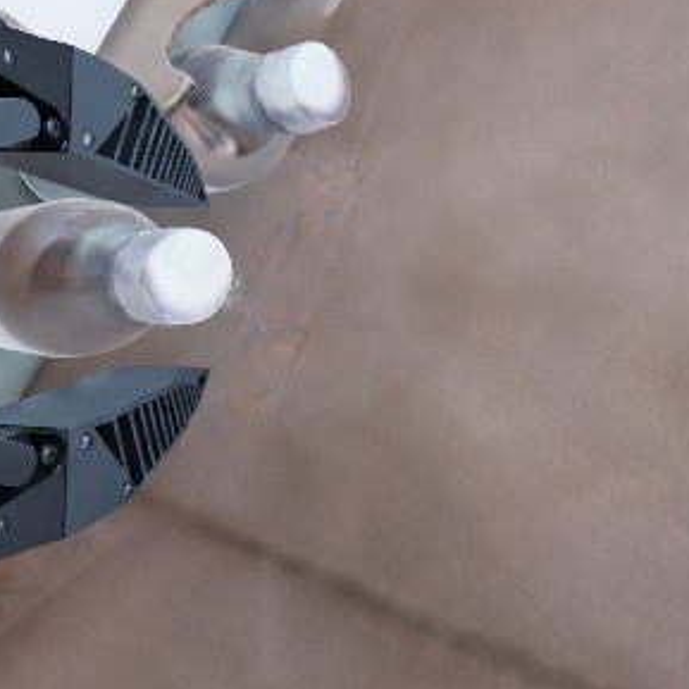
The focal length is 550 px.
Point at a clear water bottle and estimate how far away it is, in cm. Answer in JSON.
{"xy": [94, 299], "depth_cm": 17.7}
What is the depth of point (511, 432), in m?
0.153
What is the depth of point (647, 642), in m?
0.114
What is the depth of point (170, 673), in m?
0.143
